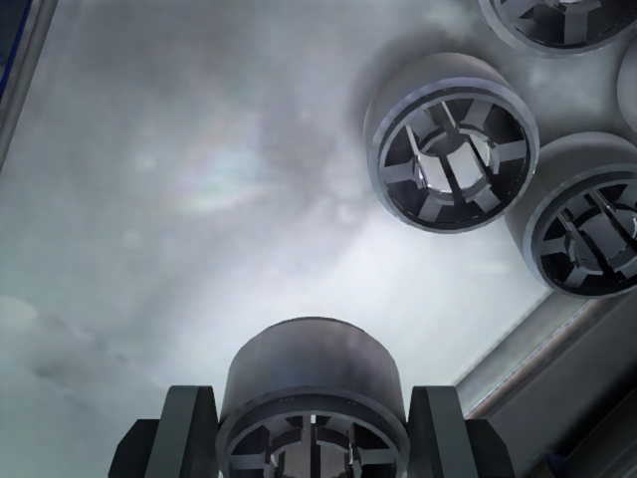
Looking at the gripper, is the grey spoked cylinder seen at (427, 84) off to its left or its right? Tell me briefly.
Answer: right
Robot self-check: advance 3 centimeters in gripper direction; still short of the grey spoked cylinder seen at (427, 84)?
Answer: yes
